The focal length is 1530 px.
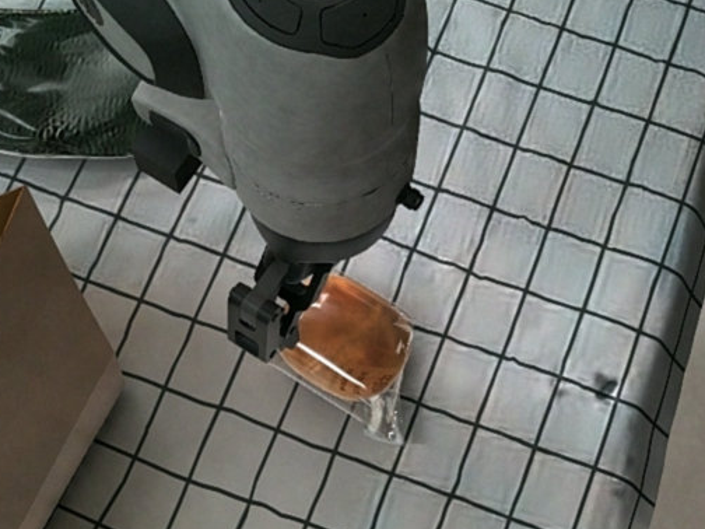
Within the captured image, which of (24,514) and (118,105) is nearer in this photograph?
(24,514)

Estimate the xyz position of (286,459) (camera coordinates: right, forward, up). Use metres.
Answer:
(-0.041, 0.945, -0.121)

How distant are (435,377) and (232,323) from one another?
223 mm

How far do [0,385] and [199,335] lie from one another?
0.736 ft

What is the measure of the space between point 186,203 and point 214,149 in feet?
1.109

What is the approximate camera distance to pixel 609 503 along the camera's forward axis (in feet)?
3.065

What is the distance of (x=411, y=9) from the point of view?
0.560 meters

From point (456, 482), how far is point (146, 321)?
0.223m

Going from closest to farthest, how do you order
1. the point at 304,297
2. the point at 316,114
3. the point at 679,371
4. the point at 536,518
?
the point at 316,114, the point at 304,297, the point at 536,518, the point at 679,371

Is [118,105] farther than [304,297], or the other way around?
[118,105]

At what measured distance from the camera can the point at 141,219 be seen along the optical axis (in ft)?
3.296

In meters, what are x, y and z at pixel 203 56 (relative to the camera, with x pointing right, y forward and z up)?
(-0.059, 0.600, 0.082)

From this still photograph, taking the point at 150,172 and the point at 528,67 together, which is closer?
the point at 150,172

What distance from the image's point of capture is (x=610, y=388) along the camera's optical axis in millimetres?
960

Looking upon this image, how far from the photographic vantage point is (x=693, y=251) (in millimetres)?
1008

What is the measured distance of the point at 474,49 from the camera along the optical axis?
1.049m

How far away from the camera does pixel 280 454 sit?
37.26 inches

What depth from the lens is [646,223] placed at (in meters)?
0.999

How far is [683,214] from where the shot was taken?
1004 millimetres

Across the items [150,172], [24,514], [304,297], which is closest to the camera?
[150,172]

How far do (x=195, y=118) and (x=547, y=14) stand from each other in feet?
1.444

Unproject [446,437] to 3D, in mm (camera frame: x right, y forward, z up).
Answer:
(59, 950, -108)

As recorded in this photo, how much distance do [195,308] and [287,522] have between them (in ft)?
0.499
